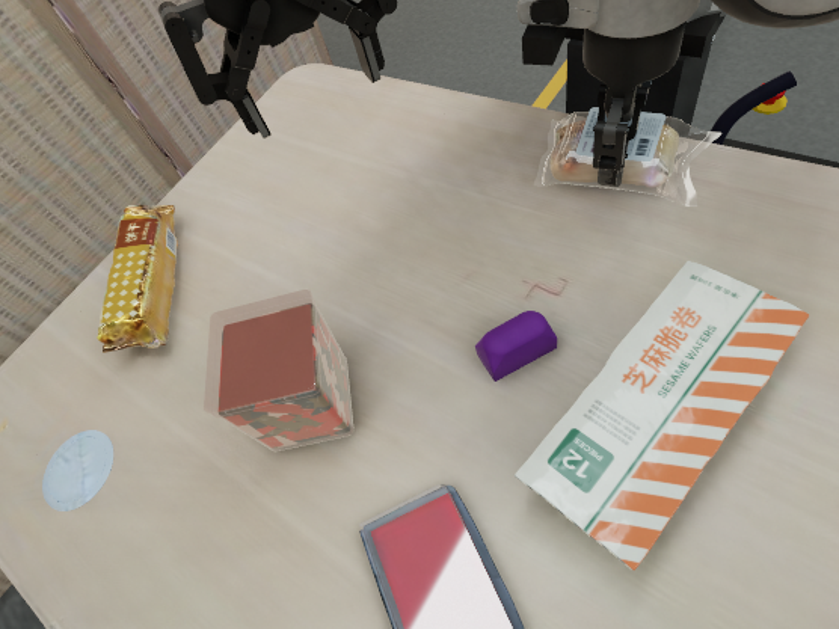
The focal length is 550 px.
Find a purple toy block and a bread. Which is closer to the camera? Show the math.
Purple toy block: pixel (501, 359), depth: about 45.4 cm
Bread: pixel (669, 165), depth: about 51.1 cm
Compare the depths: 45.4 < 51.1
Closer to the camera: purple toy block
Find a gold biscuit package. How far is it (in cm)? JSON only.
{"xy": [142, 291], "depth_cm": 58.2}
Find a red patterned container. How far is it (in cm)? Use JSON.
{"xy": [284, 370], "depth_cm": 40.4}
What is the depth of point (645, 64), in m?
0.436
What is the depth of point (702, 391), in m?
0.377
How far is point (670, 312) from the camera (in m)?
0.417
